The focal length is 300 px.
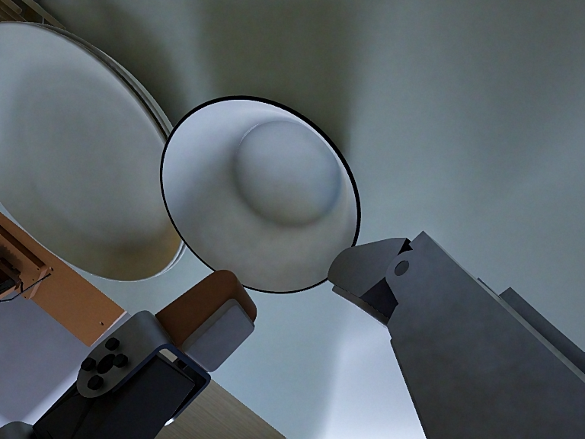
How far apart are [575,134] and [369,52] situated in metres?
0.108

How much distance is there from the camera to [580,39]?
13.2 cm

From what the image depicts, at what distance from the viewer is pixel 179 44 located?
188 millimetres

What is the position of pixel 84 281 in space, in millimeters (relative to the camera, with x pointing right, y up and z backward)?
(-491, -146, -715)

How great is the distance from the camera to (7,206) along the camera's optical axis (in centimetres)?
26.6

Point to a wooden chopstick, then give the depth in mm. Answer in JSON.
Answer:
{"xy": [31, 4], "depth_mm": 199}

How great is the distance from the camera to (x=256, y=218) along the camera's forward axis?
0.715 ft

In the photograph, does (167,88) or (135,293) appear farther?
(135,293)

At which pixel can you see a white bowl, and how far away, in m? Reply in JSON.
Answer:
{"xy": [238, 163], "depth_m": 0.206}

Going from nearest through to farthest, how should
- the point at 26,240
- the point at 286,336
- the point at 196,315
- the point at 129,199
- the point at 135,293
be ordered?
the point at 196,315 → the point at 129,199 → the point at 286,336 → the point at 135,293 → the point at 26,240

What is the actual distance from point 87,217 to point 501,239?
32.5 cm

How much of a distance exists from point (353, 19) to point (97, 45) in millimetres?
172

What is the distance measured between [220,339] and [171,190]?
96mm

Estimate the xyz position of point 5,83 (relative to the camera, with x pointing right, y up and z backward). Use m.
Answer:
(-0.208, 0.099, -0.221)

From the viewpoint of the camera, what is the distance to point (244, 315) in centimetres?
11.6

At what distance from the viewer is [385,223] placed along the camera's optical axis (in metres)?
0.201

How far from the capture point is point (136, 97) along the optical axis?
17.8 cm

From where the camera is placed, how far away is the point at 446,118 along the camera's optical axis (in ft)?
0.530

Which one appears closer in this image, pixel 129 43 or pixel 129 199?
pixel 129 43
